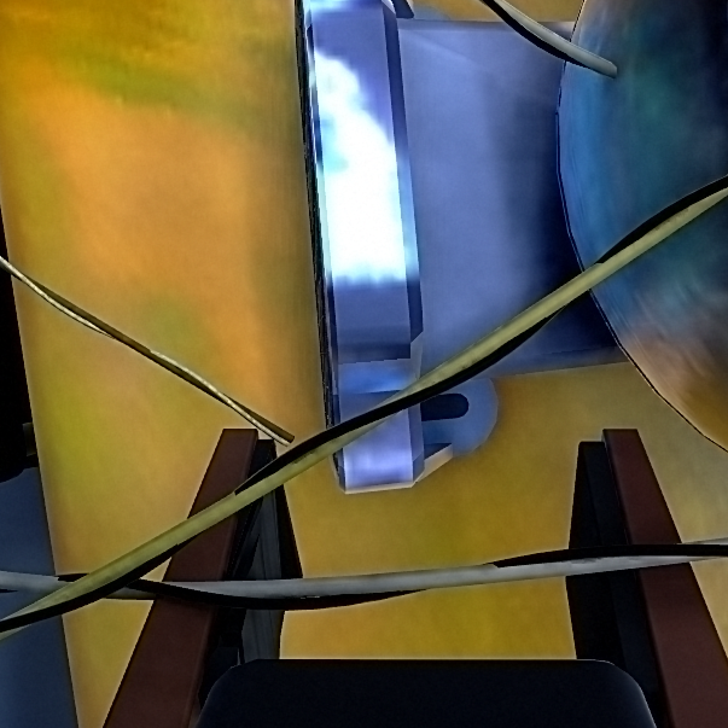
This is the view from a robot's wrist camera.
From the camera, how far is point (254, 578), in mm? 108 mm
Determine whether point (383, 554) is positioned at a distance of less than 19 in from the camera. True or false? True
